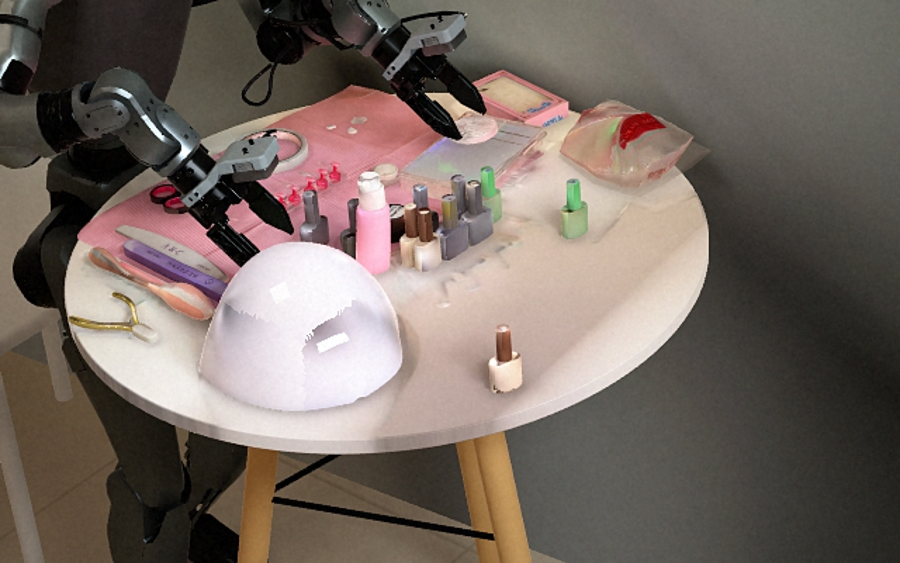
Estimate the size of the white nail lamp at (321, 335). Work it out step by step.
Physical size: about 19.2 cm
Edge pixels: (219, 301), (402, 362)
Size in pixels = sqrt((402 - 219)^2 + (362 - 301)^2) = 193 px
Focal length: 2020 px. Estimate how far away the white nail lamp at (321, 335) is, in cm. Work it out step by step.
Distance from the camera = focal length * physical size / size in pixels = 2020 * 19.2 / 193 = 201.0 cm
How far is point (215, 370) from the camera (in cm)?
201.6
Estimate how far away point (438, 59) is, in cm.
232.7
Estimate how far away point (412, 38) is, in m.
2.290
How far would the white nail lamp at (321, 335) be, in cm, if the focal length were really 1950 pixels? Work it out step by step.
Distance from the camera = focal length * physical size / size in pixels = 1950 * 19.2 / 193 = 194.0 cm
